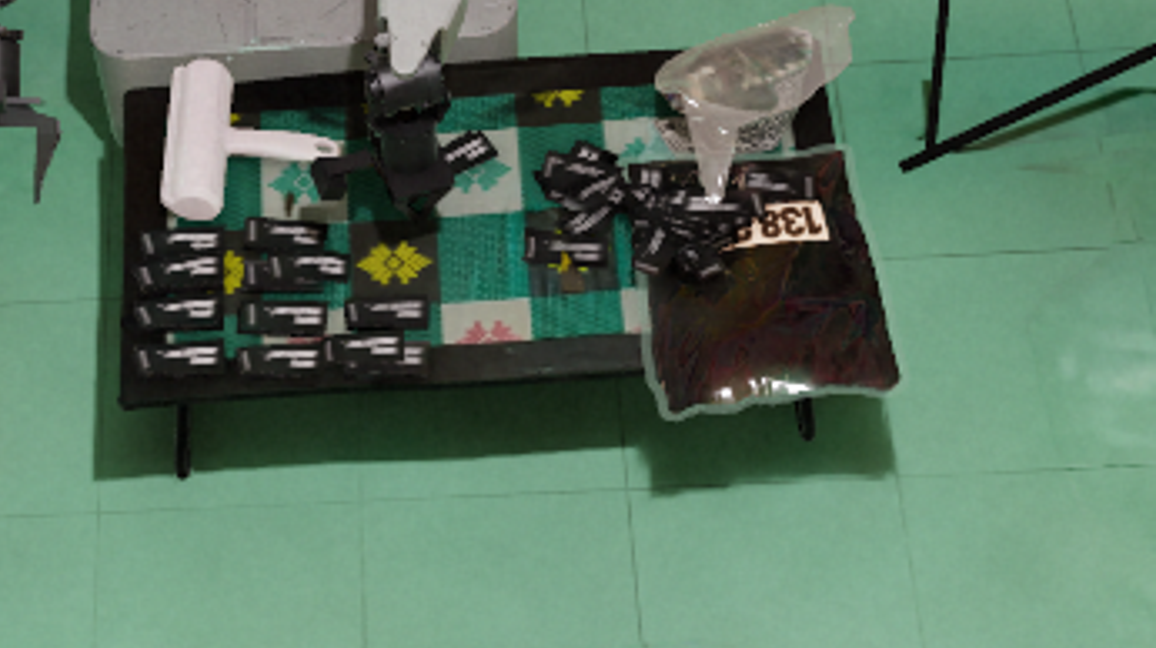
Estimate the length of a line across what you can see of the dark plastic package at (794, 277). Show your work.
Physical span ≈ 25.7 cm
Endpoints: (638, 295), (884, 267)
Apparent span = √((884 - 638)² + (295 - 267)²) = 248 px
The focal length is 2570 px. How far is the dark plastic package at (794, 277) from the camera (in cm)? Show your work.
Distance = focal length · physical span / apparent span = 2570 · 25.7 / 248 = 266.3 cm
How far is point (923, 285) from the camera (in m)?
3.000
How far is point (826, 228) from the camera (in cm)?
270.9
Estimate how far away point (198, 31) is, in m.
2.982
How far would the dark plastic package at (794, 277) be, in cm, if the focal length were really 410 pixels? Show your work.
Distance = focal length · physical span / apparent span = 410 · 25.7 / 248 = 42.5 cm
